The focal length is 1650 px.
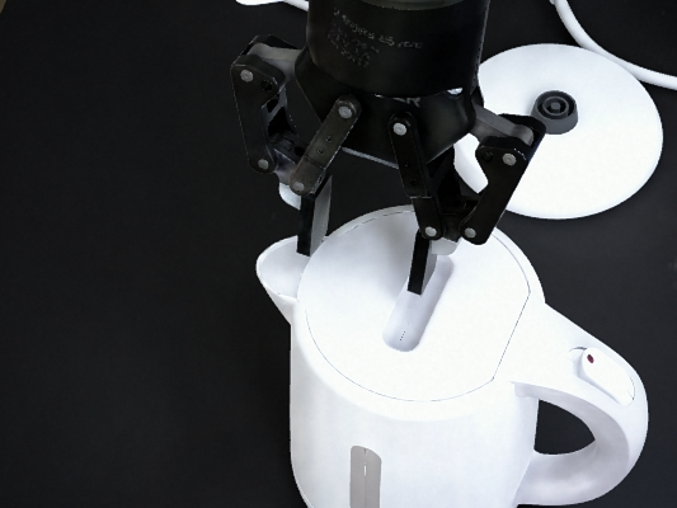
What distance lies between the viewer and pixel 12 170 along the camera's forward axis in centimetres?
105.0

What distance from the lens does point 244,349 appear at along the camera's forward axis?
0.967 m

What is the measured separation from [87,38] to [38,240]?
16.8 centimetres

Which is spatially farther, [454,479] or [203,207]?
[203,207]

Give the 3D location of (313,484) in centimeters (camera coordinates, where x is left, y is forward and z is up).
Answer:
(1.3, 86.4, -12.1)

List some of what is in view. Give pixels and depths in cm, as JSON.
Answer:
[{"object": "extension cord cable", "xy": [584, 45], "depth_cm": 108.1}]

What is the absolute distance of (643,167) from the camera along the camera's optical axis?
1.016 metres

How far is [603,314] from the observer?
974 millimetres

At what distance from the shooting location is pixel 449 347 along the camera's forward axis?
77.5 centimetres

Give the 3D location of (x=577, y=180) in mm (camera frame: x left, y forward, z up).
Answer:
(-145, 1008, 44)

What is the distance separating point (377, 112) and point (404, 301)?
0.120m

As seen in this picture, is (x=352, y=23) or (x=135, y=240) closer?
(x=352, y=23)

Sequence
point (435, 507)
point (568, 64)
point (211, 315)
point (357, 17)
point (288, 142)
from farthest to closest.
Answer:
point (568, 64) → point (211, 315) → point (435, 507) → point (288, 142) → point (357, 17)

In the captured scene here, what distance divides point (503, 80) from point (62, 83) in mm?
290

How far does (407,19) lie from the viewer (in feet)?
2.133

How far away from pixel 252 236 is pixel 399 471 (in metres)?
0.258

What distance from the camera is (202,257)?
1006 millimetres

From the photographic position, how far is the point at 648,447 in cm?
92.2
